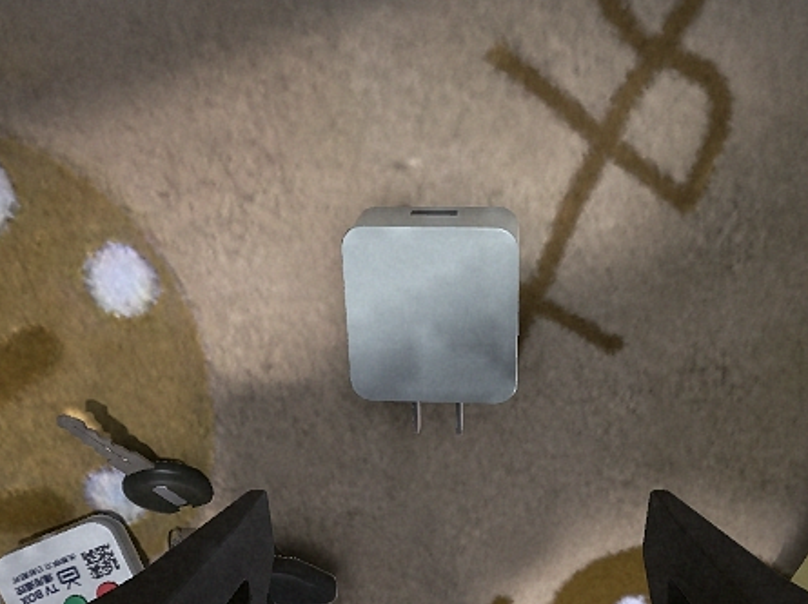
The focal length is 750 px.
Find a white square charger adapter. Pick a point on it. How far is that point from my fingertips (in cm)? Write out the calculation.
Where the fingertips would meet: at (458, 520), depth ≈ 12.9 cm
White square charger adapter: at (427, 303), depth ≈ 19.9 cm
Forward = object depth - fingertip depth = 19.9 - 12.9 = 7.0 cm
Right of the fingertips ≈ -0.8 cm
Down from the fingertips ≈ -3.7 cm
Total distance = √(forward² + right² + down²) = √(7.0² + (-0.8)² + (-3.7)²) = 8.0 cm
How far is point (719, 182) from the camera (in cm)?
21.1
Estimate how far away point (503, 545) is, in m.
0.264
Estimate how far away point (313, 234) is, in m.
0.217
